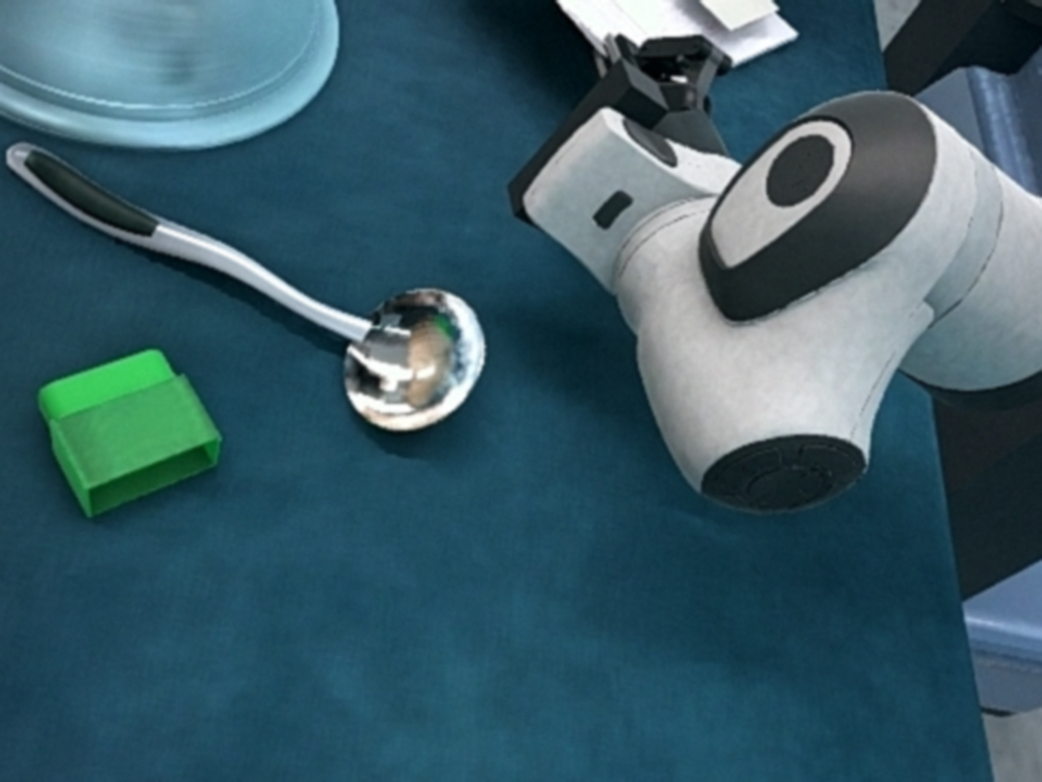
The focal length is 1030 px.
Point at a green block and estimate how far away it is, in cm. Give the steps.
Pixel: (92, 420)
Edge pixels: (104, 364), (155, 490)
Apparent size = sqrt((155 - 104)**2 + (490 - 364)**2) = 136 px
True size ~ 6.2 cm
Distance = focal length * true size / apparent size = 1030 * 6.2 / 136 = 47.0 cm
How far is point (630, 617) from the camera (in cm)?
53.6
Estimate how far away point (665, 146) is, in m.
0.49
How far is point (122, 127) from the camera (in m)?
0.57
